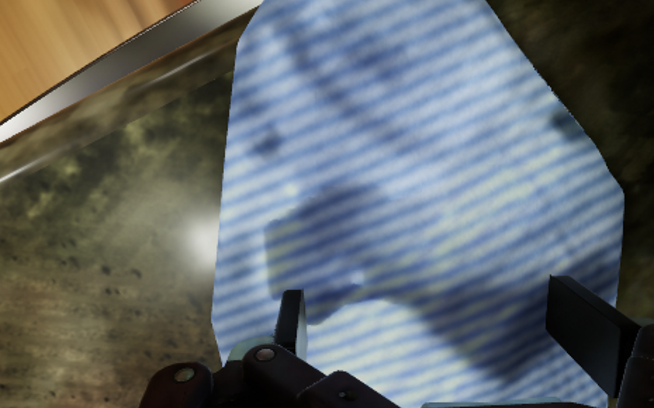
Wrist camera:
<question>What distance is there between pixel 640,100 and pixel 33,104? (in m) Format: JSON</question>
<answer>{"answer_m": 0.268}</answer>
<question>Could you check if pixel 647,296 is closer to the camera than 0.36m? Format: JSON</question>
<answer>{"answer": true}</answer>
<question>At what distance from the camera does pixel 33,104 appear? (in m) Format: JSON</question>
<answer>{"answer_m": 0.216}</answer>
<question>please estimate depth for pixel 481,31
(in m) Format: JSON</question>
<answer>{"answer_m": 0.147}</answer>
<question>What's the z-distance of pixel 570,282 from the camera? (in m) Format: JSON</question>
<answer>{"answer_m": 0.143}</answer>
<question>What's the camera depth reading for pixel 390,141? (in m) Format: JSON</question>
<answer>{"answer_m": 0.148}</answer>
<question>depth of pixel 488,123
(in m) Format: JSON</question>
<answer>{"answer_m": 0.152}</answer>
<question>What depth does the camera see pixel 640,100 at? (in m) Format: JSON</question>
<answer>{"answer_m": 0.160}</answer>
